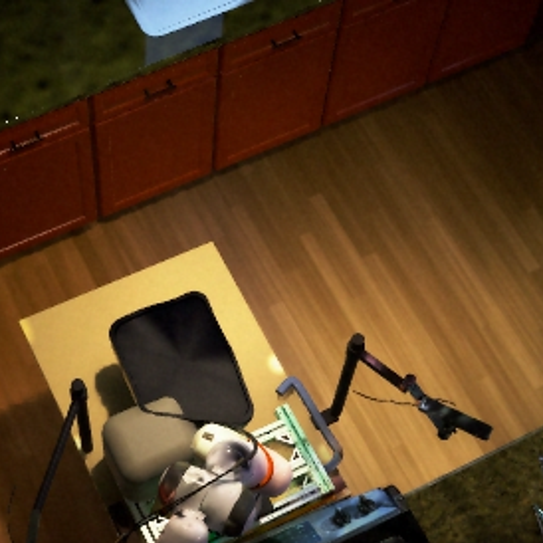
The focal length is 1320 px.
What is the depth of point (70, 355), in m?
3.671
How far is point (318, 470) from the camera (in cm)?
352.5
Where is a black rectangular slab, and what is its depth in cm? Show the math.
Position in the image: (191, 345)
Edge pixels: (154, 305), (204, 421)
Span in pixels = √((204 − 154)² + (421 − 305)²) = 126 px
Real span ≈ 34.5 cm
Depth = focal length × real span / span in pixels = 1320 × 34.5 / 126 = 361.4 cm
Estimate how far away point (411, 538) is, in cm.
337.3
